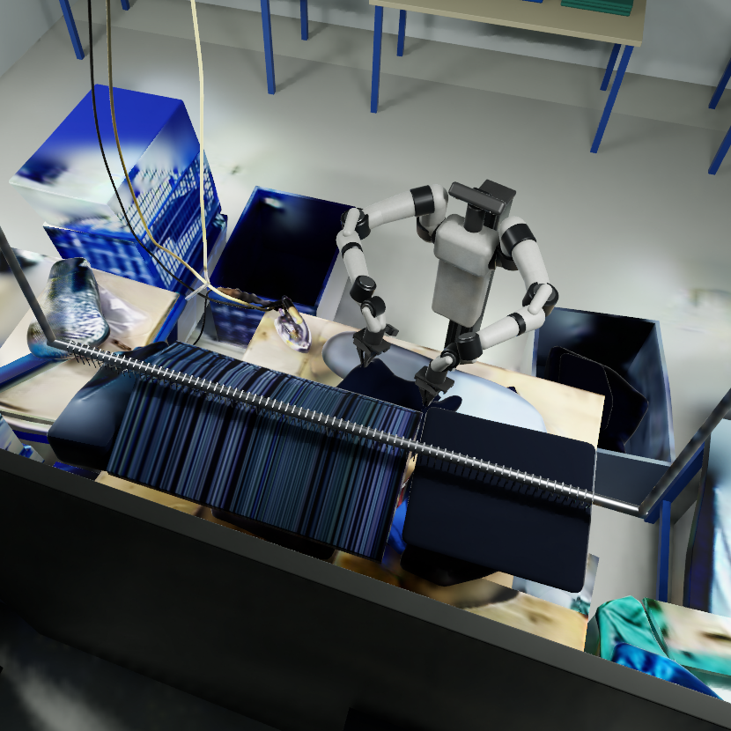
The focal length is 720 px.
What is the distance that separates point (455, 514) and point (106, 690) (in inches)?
67.43

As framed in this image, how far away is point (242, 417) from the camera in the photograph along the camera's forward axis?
5.531 ft

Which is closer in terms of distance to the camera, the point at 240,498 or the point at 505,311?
the point at 240,498

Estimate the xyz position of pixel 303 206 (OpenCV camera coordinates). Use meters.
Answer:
(-0.309, -0.788, 3.602)

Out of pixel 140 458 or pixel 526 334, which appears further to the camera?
pixel 526 334

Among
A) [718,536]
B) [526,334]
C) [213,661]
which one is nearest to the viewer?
[213,661]

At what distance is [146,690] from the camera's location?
2.524 m

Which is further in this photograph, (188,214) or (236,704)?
(188,214)

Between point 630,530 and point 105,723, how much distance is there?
215.9 cm

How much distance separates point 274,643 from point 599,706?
0.706 meters

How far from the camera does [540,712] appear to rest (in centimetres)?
129.5

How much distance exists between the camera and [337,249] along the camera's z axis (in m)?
3.347

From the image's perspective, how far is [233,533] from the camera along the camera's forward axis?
120.6 cm

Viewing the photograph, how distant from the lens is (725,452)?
2.416m

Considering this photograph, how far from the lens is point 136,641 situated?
6.853ft

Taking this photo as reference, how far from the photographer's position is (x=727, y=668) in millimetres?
1955

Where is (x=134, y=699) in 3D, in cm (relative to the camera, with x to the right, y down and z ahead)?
(-82.9, 119.9, 250.2)

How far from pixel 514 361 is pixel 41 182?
2205 mm

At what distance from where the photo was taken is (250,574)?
1.241 meters

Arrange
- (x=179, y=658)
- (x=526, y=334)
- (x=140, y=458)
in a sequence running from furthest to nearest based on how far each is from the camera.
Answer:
(x=526, y=334)
(x=179, y=658)
(x=140, y=458)

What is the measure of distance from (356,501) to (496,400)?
887mm

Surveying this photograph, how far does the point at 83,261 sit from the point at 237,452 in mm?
1382

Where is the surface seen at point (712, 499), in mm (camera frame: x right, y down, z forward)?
(1108, 431, 2317)
